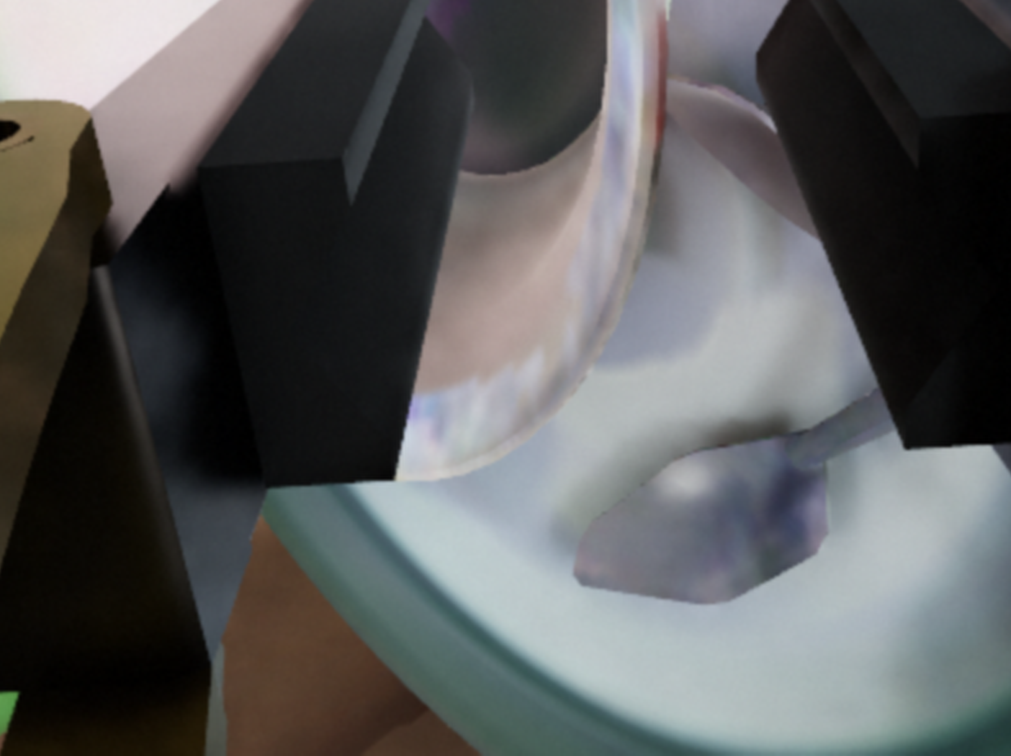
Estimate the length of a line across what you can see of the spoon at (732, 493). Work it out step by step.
Real span: about 2.4 cm
Opposite edges: (709, 447), (774, 576)
Span in the image = sqrt((774 - 709)^2 + (576 - 447)^2) = 144 px
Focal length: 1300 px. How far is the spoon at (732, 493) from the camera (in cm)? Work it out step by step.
Depth = focal length * real span / span in the image = 1300 * 2.4 / 144 = 21.7 cm
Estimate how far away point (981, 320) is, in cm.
7.0
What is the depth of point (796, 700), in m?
0.215
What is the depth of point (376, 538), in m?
0.278
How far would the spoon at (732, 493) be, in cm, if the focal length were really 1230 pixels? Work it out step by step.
Depth = focal length * real span / span in the image = 1230 * 2.4 / 144 = 20.5 cm
